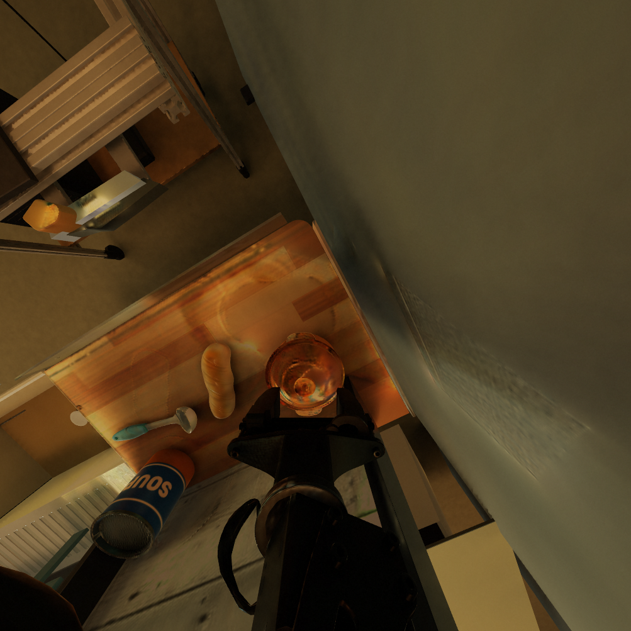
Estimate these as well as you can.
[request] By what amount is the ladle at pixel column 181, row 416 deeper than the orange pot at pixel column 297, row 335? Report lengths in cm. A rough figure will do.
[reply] 5
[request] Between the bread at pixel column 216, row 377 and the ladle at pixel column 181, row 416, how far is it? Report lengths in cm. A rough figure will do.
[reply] 10
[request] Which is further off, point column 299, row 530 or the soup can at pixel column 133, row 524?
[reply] soup can at pixel column 133, row 524
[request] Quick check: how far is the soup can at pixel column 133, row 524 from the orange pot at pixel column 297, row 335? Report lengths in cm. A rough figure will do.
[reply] 27
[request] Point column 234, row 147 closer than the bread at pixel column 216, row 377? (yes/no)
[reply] No.
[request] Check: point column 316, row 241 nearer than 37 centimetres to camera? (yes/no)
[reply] Yes.
